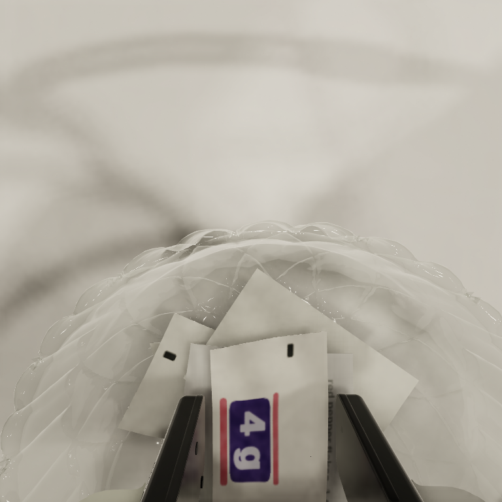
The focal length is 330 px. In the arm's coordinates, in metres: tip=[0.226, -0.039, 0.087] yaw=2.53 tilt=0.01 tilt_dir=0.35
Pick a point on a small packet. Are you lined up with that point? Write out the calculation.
Small packet: at (251, 377)
Spot straight below the gripper: (270, 415)
Gap right in the image ~ -0.005 m
Gap up in the image ~ 0.011 m
Image right, in the arm's axes = (cos(yaw), sin(yaw)) = (cos(2.53), sin(2.53)) = (-0.819, 0.574)
Image up, in the arm's axes = (-sin(yaw), cos(yaw)) = (-0.574, -0.819)
Move = gap right * image right + gap up * image up = -0.005 * (-0.819, 0.574) + 0.011 * (-0.574, -0.819) = (-0.002, -0.012) m
Target = tip + move = (0.226, -0.039) + (-0.002, -0.012) = (0.224, -0.051) m
Distance to move = sqrt((-0.002)**2 + (-0.012)**2) = 0.012 m
Lined up (within 0.02 m)? 0.012 < 0.02, so yes
